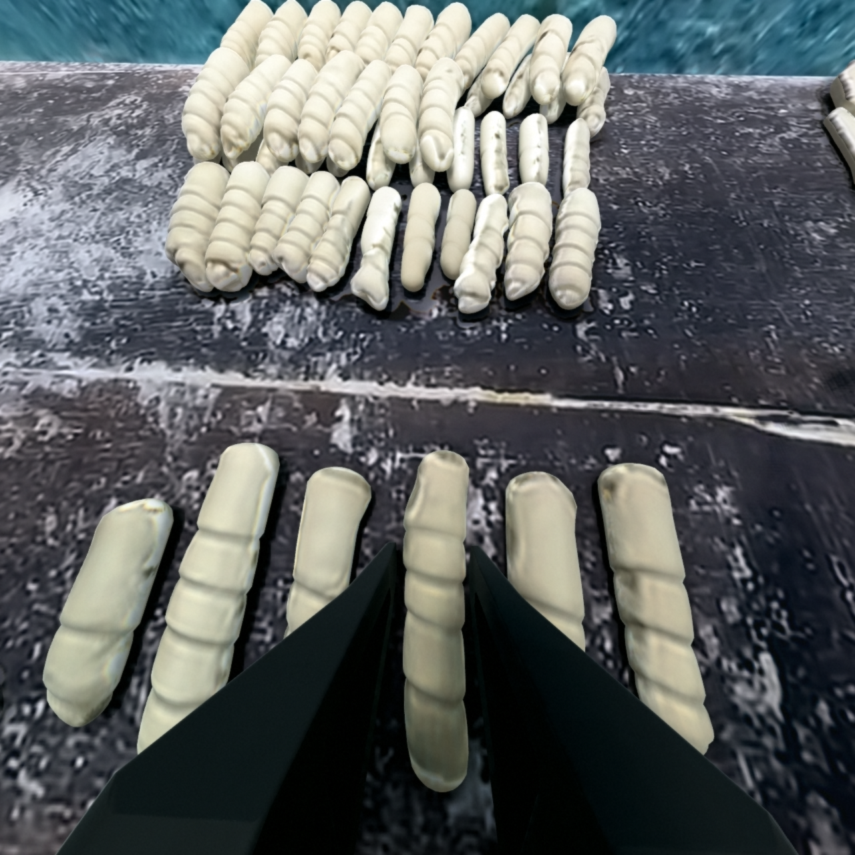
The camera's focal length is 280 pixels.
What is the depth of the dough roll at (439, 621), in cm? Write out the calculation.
True span ≈ 2.0 cm
Endpoints: (405, 621), (464, 621)
Span in pixels = 464 − 405 = 59 px
Distance from the camera = focal length × true span ÷ span in pixels = 280 × 2.0 ÷ 59 = 9.5 cm
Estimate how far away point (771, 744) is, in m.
0.09
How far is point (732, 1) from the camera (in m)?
0.22
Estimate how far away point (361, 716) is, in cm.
7.0
